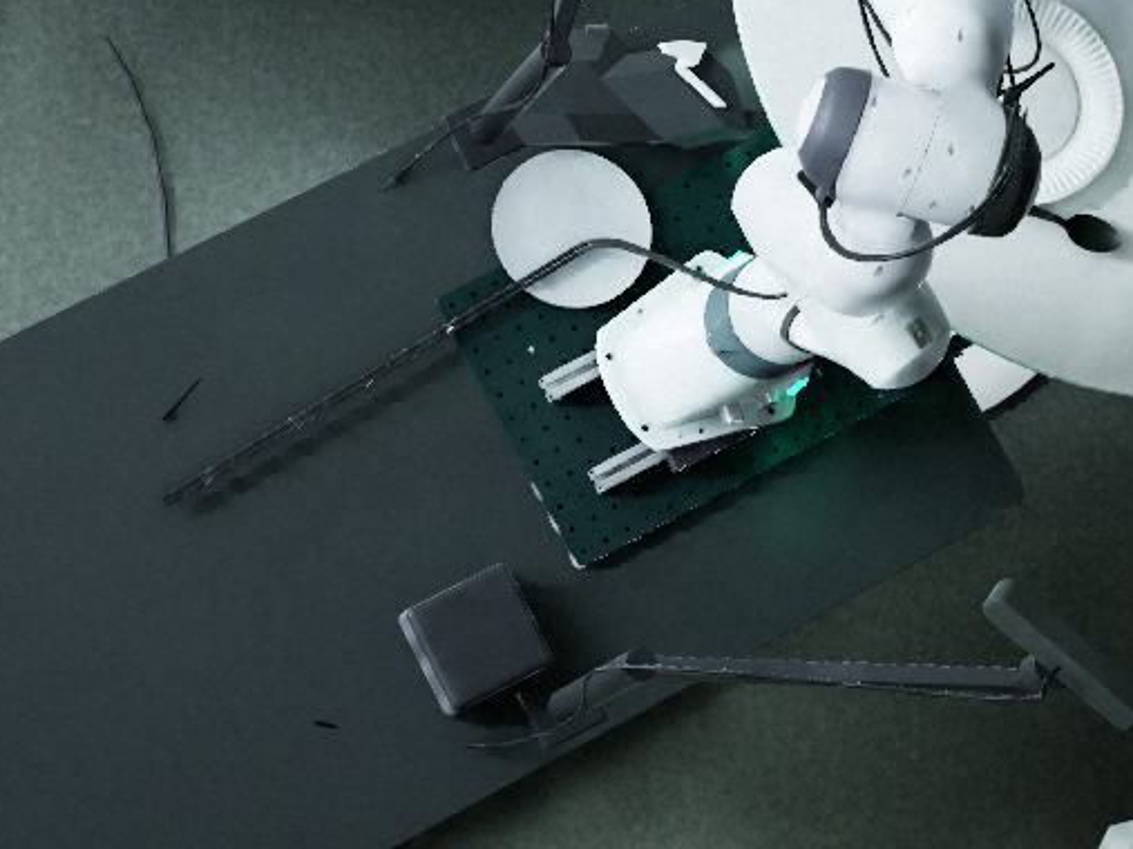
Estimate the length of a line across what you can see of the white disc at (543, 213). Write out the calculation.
Physical span ~ 15.8 cm
Edges: (491, 226), (639, 191)
Apparent span = sqrt((639 - 491)**2 + (226 - 191)**2) = 152 px
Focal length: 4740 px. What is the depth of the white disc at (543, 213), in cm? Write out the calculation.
Depth = focal length * physical span / apparent span = 4740 * 15.8 / 152 = 492.7 cm
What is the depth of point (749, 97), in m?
4.885
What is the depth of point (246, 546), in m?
4.655
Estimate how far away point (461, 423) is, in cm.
473.6
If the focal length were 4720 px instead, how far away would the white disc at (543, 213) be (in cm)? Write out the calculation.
Depth = focal length * physical span / apparent span = 4720 * 15.8 / 152 = 490.6 cm
